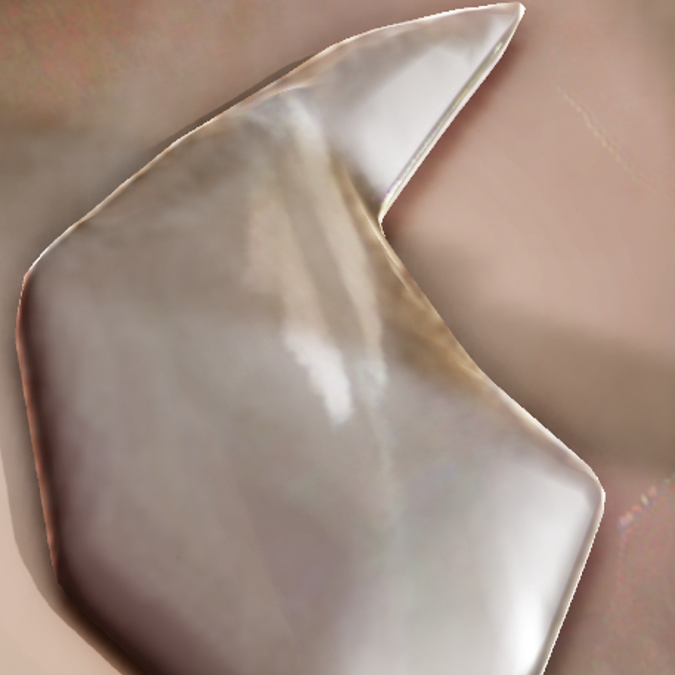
How far away does point (204, 594) sit from the point where this was shot? No need to be exact.
Answer:
Roughly 84cm from the viewpoint.
Point (90, 234) is less than 200cm from camera, true? True or false?
Answer:
true
What is the distance between the camera and point (324, 194)? No need to be exact.
Answer:
The camera is 90cm from point (324, 194).
depth from camera for point (188, 437)
No need to be exact.
Answer:
The camera is 86cm from point (188, 437).
Along the viewing direction, how far away is point (433, 24)? No need to be exact.
Answer:
Its depth is about 94cm.
How far back from the lens is point (375, 655)? No need to be exact.
Answer:
That's 84cm.
